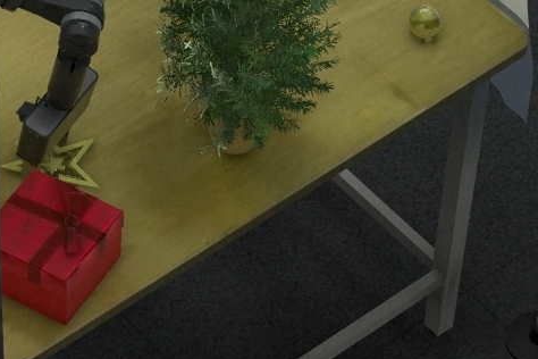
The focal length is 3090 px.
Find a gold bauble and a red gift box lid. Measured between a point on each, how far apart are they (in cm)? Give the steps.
Gold bauble: pixel (419, 21), depth ≈ 467.7 cm
Red gift box lid: pixel (44, 242), depth ≈ 433.1 cm
Offset in the image plane ≈ 65.3 cm
Depth offset = 467.7 - 433.1 = 34.6 cm
Distance = √(offset in the image plane² + depth offset²) = √(65.3² + 34.6²) = 73.9 cm
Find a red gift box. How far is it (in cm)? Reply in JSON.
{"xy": [14, 281], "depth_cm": 436.0}
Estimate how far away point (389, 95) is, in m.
4.639
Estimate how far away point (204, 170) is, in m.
4.547
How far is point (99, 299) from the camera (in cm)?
439.9
